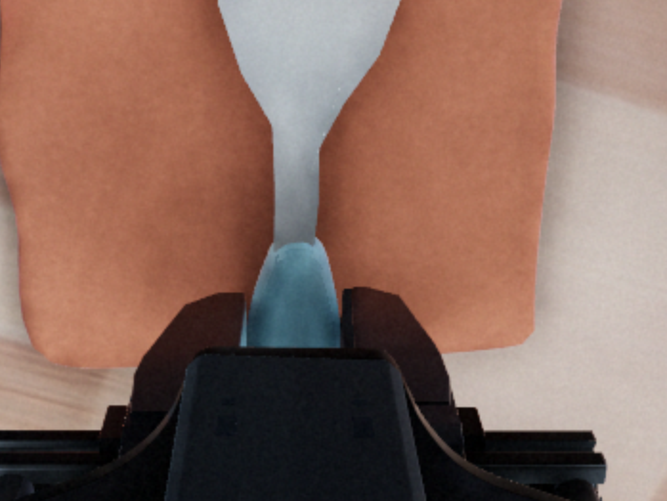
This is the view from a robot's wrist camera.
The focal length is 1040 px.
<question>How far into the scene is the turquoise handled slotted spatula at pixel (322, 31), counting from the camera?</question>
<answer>0.181 m</answer>
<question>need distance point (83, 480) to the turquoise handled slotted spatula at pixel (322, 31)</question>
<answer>0.086 m</answer>
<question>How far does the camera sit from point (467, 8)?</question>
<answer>0.190 m</answer>
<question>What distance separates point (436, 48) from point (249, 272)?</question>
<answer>0.060 m</answer>
